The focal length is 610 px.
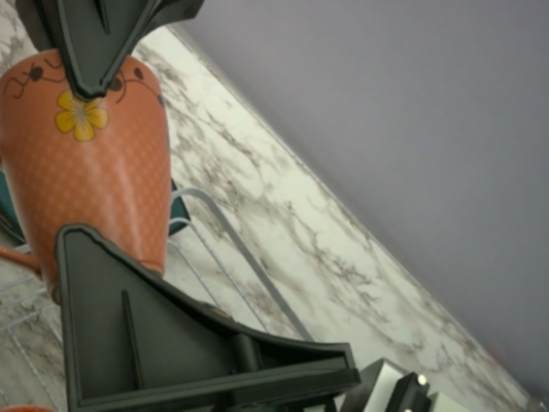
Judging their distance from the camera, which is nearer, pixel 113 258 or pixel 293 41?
pixel 113 258

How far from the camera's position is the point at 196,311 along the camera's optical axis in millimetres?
229

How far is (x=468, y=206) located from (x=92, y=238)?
657 millimetres

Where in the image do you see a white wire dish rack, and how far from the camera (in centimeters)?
(286, 307), 53.1 centimeters

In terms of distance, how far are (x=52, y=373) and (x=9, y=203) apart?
0.489 ft

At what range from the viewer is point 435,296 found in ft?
2.908

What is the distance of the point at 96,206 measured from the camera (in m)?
0.255

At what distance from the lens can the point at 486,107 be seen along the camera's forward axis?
29.63 inches

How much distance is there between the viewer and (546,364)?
85.0 centimetres

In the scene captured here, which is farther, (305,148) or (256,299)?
(305,148)

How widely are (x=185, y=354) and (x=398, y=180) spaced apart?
654mm

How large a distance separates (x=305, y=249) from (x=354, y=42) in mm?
276

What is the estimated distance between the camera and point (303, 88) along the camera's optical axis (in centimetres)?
85.9

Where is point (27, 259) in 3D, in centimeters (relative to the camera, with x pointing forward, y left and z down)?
(26.3, 10.7, 2.3)

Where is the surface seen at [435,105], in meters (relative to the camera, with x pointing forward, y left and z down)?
(0.781, -0.203, -0.127)

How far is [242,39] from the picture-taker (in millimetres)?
873

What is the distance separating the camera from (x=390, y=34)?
77.3cm

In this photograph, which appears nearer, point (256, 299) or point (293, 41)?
point (256, 299)
